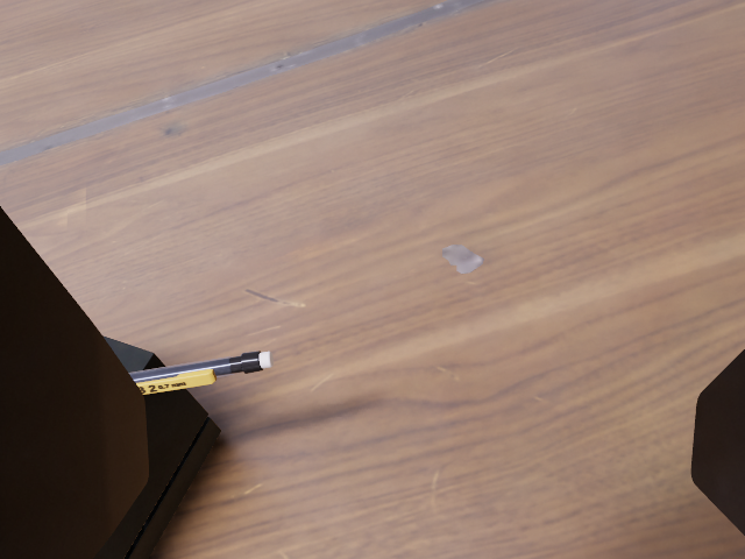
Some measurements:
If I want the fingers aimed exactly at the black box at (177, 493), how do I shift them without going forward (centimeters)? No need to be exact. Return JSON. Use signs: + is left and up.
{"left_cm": 10, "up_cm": -12}
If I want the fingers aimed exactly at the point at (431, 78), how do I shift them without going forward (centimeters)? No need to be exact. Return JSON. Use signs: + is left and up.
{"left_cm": -3, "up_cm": 8}
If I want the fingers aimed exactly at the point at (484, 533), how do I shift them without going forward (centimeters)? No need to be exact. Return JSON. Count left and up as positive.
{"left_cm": -4, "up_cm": -12}
